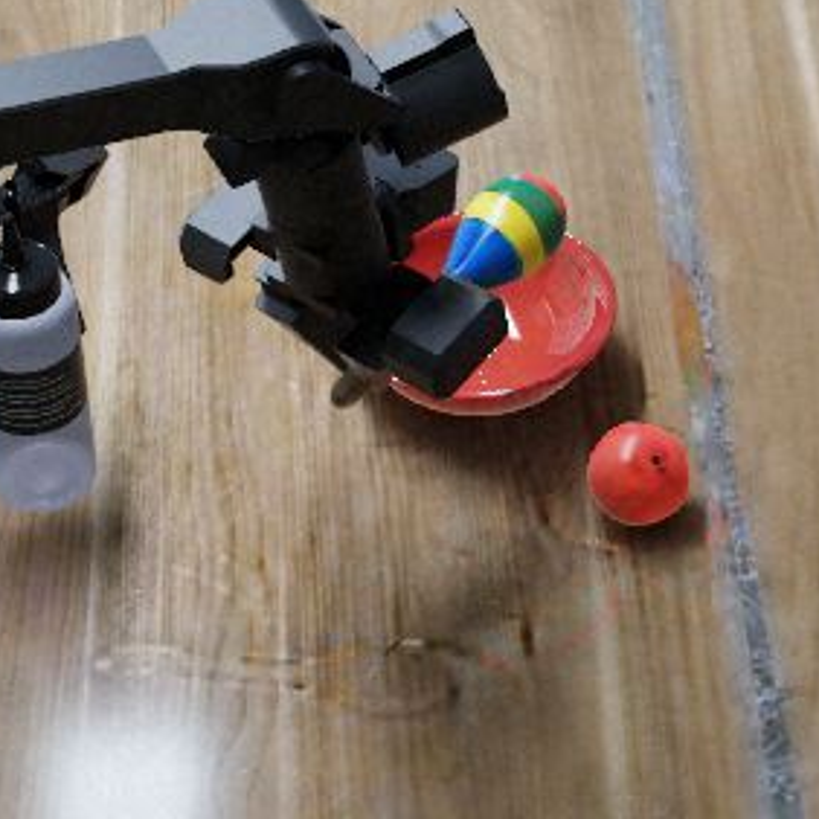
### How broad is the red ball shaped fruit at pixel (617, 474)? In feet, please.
0.2

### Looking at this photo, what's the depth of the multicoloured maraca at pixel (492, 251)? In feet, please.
6.5

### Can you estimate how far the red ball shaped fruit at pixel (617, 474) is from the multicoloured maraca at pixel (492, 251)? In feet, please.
0.5

